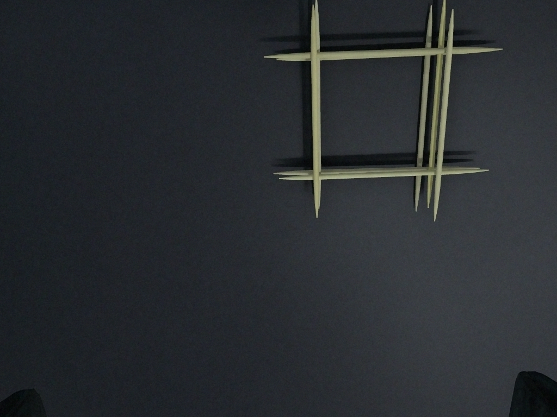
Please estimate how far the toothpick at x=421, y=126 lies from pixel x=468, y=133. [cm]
1.5 cm or so.
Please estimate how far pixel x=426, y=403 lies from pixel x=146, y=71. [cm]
15.6 cm or so.
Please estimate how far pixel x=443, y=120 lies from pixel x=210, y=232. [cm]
7.9 cm or so.
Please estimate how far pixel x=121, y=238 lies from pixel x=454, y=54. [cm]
11.5 cm or so.
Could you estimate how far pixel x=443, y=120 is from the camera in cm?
It's 16.4 cm away.
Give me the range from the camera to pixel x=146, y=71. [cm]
Its depth is about 16.7 cm.
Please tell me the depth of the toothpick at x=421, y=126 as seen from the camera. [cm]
I'd estimate 17.2 cm.
